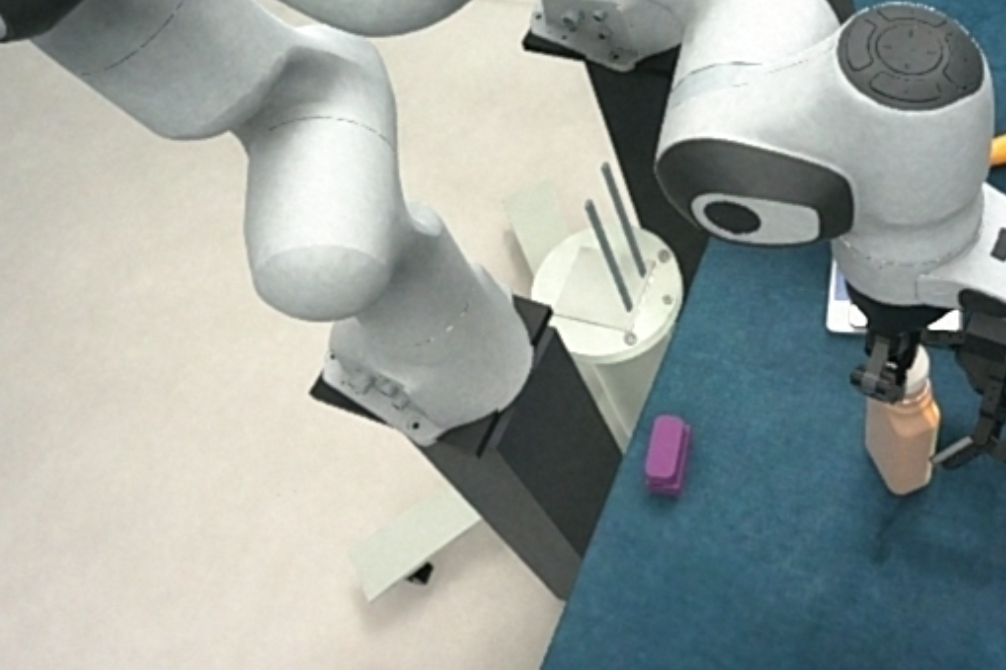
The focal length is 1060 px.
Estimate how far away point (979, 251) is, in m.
0.604
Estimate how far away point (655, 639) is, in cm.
89.9
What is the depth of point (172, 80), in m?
0.648
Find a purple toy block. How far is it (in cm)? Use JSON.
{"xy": [667, 471], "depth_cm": 94.0}
